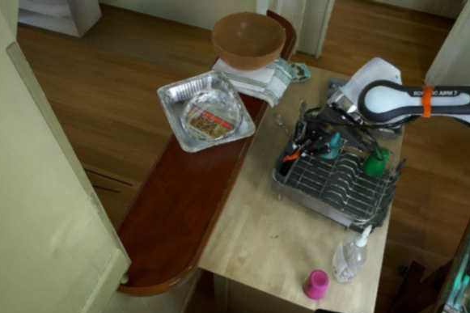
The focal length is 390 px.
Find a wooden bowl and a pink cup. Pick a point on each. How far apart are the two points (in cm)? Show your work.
Wooden bowl: pixel (240, 32), depth ≈ 160.2 cm
Pink cup: pixel (317, 290), depth ≈ 116.1 cm
Offset across the image ≈ 92.9 cm
Depth offset = 160.2 − 116.1 = 44.1 cm
Straight-line distance = √(offset across the image² + depth offset²) = √(92.9² + 44.1²) = 102.8 cm
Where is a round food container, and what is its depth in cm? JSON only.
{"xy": [222, 116], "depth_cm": 138.1}
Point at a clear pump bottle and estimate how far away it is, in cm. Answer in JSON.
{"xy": [349, 262], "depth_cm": 111.3}
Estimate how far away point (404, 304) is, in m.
1.76
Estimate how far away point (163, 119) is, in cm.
281.8
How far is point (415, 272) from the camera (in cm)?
207.1
